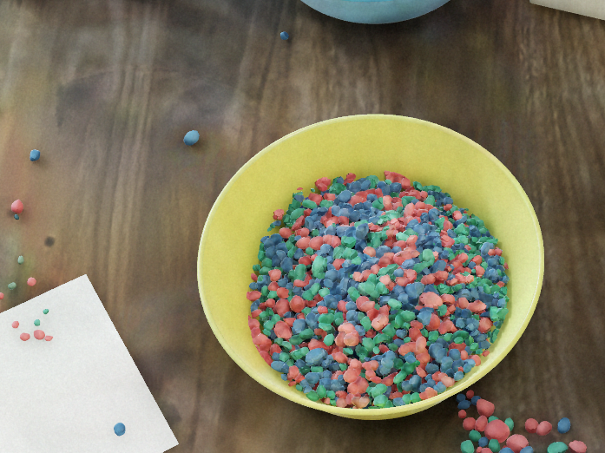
The camera sees the point at (x=127, y=324) at a depth of 4.3 ft.
Taking depth into account, the point at (x=100, y=26) and the point at (x=597, y=75) are 0.9 ft apart.
Relative to the camera, the point at (x=100, y=26) sits at a depth of 4.7 ft.
